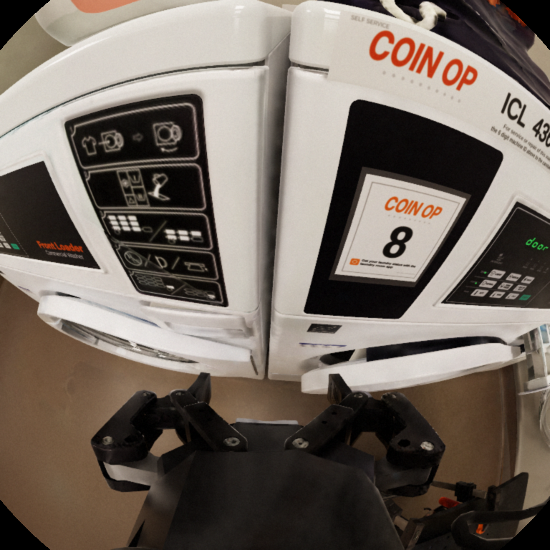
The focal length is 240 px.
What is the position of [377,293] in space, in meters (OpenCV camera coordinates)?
(0.092, 0.016, 0.207)

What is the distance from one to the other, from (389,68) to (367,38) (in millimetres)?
18

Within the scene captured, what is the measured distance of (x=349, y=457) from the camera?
2.81 inches

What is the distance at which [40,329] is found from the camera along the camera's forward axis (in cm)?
102.7

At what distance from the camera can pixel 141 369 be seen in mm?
1007

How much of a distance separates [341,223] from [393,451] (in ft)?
0.431

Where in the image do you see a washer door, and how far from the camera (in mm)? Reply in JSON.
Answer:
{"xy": [402, 371], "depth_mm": 322}

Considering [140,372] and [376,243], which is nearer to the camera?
[376,243]

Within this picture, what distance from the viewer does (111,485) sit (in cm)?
5.8

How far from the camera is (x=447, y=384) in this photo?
1.005m

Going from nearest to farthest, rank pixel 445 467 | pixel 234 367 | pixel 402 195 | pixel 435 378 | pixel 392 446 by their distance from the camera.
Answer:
1. pixel 392 446
2. pixel 402 195
3. pixel 234 367
4. pixel 435 378
5. pixel 445 467

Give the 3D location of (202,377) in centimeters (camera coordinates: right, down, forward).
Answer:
(-4.9, 6.9, 15.2)

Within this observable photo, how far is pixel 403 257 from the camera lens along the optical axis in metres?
0.169

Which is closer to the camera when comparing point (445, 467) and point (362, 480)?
point (362, 480)

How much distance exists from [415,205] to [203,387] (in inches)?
7.04

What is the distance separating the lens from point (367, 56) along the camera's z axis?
0.074m

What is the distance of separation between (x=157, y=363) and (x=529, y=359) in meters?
1.021

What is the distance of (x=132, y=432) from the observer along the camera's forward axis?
0.241ft
